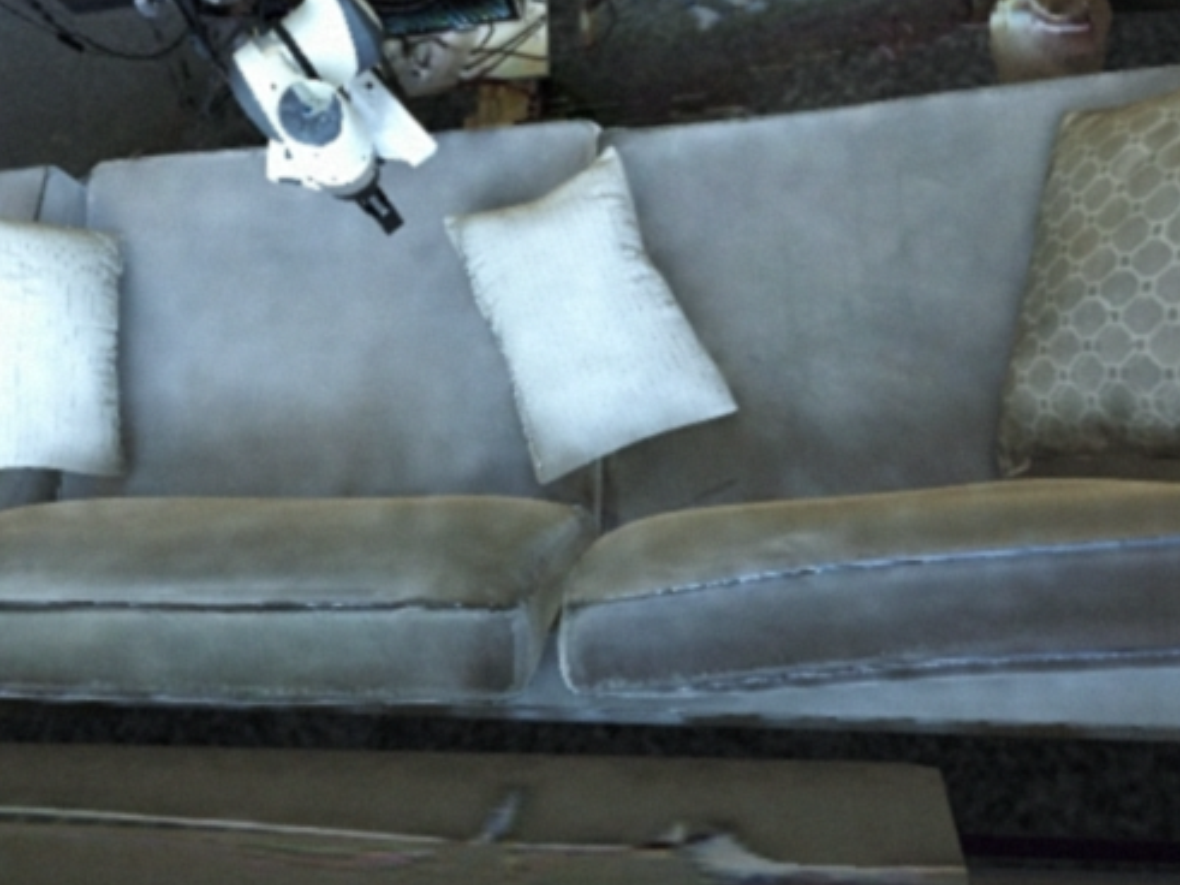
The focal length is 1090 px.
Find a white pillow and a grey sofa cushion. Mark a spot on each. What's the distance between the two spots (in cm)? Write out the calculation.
White pillow: at (10, 284), depth: about 155.0 cm
Grey sofa cushion: at (1111, 609), depth: about 93.2 cm
Offset across the image: about 130.0 cm
Depth offset = 155.0 - 93.2 = 61.8 cm
Straight-line distance = sqrt(offset across the image^2 + depth offset^2) = sqrt(130.0^2 + 61.8^2) = 143.9 cm
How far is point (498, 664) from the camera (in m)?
1.039
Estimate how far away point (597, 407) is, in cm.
143.8
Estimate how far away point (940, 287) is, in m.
1.502
